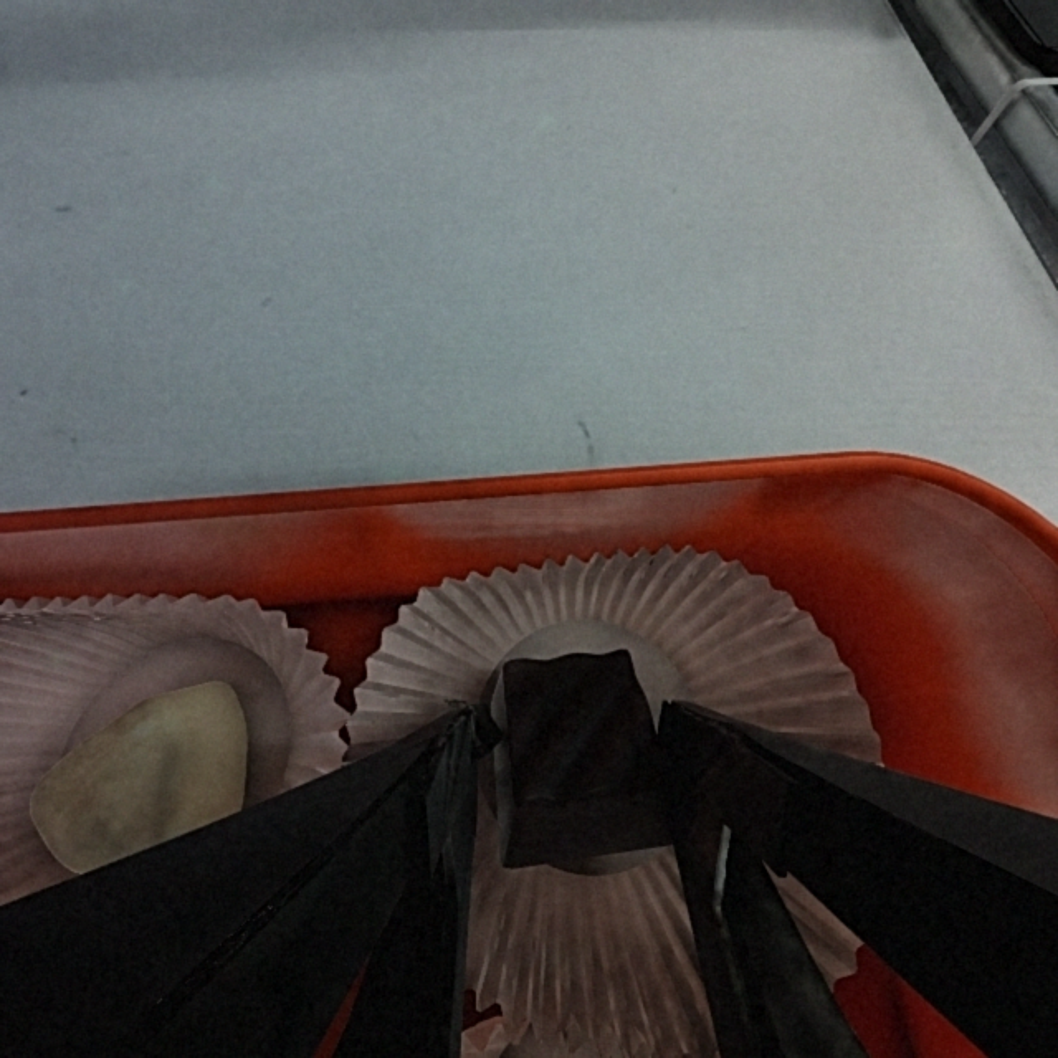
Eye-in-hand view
Width-wise, the dark square chocolate located at <582, 772> comes in at 3 cm.
The camera is separated from the dark square chocolate located at <582, 772> by 6 cm.
